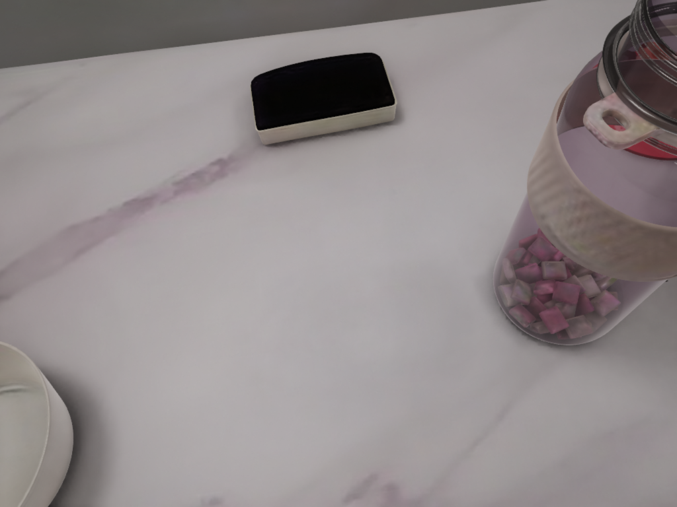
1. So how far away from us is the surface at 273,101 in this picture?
0.40 meters or so.
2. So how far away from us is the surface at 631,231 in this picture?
0.19 meters or so.
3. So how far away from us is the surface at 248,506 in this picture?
0.28 meters or so.
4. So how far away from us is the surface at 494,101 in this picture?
0.41 meters or so.
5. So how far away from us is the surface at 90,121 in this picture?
0.44 meters or so.
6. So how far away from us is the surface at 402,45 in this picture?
0.45 meters or so.
